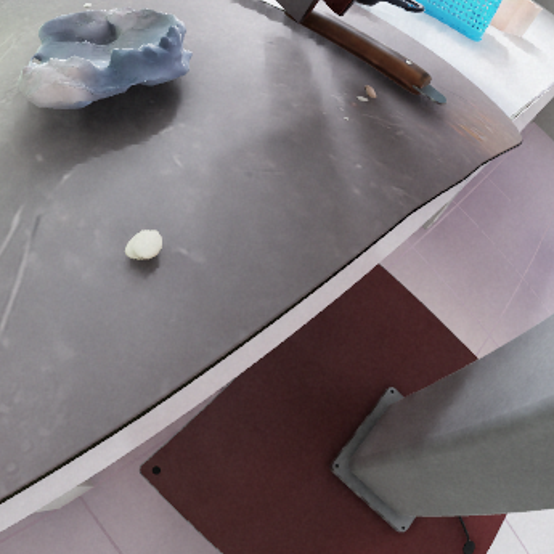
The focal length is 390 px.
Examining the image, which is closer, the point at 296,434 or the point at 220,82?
the point at 220,82

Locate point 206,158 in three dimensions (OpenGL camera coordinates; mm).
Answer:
(-21, 37, -116)

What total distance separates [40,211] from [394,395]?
0.628 metres

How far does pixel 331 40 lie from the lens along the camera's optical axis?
184 millimetres

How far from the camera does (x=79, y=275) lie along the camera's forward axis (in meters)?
0.085

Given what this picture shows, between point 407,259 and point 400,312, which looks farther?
point 407,259

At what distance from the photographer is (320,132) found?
0.137 metres

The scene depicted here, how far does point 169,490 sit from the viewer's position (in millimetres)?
466

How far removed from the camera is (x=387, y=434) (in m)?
0.500

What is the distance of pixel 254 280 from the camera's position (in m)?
0.097

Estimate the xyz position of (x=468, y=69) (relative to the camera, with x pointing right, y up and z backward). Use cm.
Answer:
(15.1, 15.3, -24.5)

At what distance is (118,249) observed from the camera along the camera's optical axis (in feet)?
0.300

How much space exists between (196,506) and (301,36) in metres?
0.540

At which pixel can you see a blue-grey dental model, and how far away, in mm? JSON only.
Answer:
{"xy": [114, 60], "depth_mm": 101}

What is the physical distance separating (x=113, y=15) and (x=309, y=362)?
22.42 inches

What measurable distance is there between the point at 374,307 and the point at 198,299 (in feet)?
2.156

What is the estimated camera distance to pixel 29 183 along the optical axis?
0.312 ft

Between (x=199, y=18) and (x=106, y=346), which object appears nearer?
(x=106, y=346)
